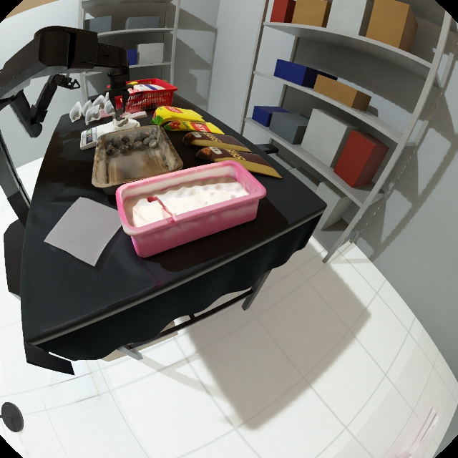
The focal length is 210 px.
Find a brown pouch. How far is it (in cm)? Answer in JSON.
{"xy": [268, 169], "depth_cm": 58.0}
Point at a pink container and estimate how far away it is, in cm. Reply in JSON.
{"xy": [222, 200], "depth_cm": 41.9}
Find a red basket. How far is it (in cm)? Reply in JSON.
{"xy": [170, 94], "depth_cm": 83.7}
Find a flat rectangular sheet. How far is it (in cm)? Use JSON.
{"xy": [78, 232], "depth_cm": 34.6}
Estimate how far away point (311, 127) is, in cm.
121.2
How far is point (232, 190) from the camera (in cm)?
45.0
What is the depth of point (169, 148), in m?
0.532
